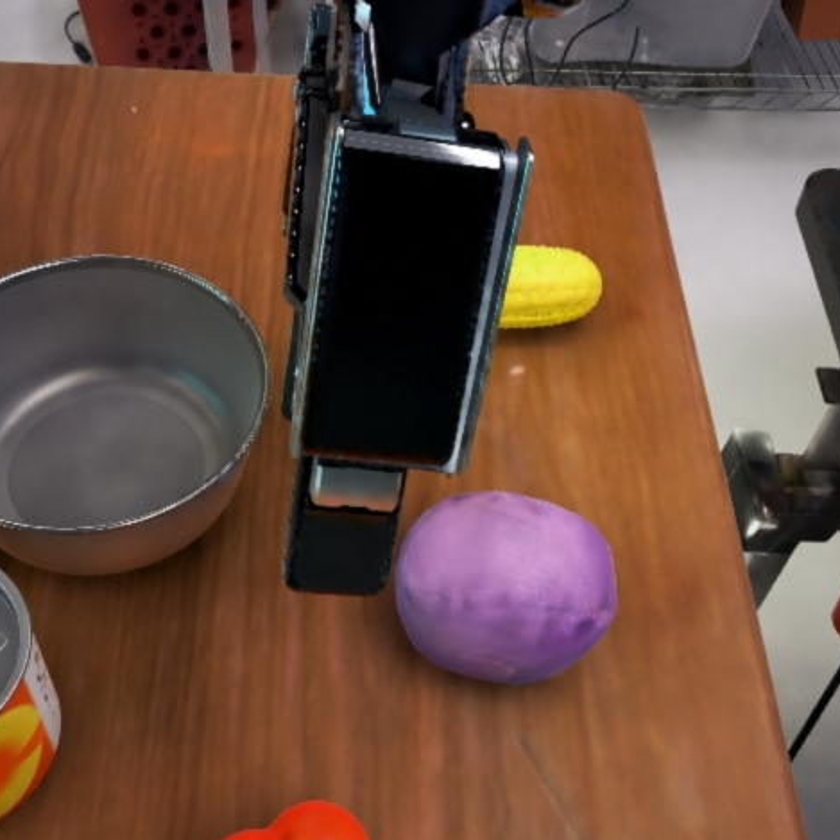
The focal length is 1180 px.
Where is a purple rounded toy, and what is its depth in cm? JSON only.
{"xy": [495, 572], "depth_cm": 34.7}
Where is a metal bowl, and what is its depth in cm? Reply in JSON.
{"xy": [86, 441], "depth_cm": 43.1}
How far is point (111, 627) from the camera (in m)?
0.388
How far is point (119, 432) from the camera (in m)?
0.435
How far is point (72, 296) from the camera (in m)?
0.430
